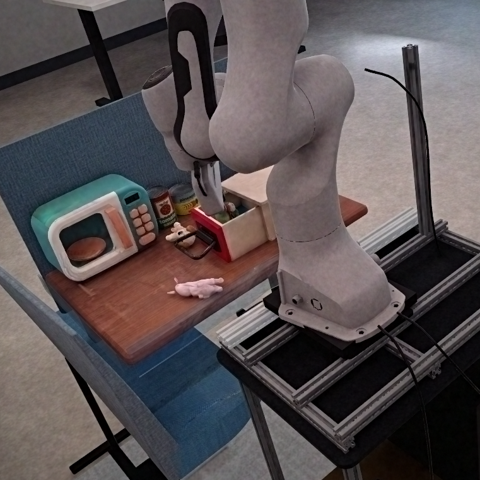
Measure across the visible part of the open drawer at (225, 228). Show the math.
Physical span ≈ 17.7 cm
Opposite edges: (180, 251), (260, 211)
Apparent span = √((260 - 180)² + (251 - 211)²) = 89 px
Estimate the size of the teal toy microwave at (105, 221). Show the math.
Physical span ≈ 23.4 cm
Opposite edges: (43, 252), (150, 200)
Apparent span = √((150 - 43)² + (252 - 200)²) = 119 px
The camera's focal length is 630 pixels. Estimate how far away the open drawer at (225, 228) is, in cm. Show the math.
Depth = focal length × physical span / apparent span = 630 × 17.7 / 89 = 125.3 cm
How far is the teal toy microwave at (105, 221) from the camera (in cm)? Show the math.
Depth = focal length × physical span / apparent span = 630 × 23.4 / 119 = 123.9 cm
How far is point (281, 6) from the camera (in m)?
0.79
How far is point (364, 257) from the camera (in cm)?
101.1
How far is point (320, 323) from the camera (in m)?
1.01
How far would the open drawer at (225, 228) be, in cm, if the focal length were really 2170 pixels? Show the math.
Depth = focal length × physical span / apparent span = 2170 × 17.7 / 89 = 431.6 cm
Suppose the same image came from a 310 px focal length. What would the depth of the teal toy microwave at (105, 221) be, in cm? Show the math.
Depth = focal length × physical span / apparent span = 310 × 23.4 / 119 = 61.0 cm
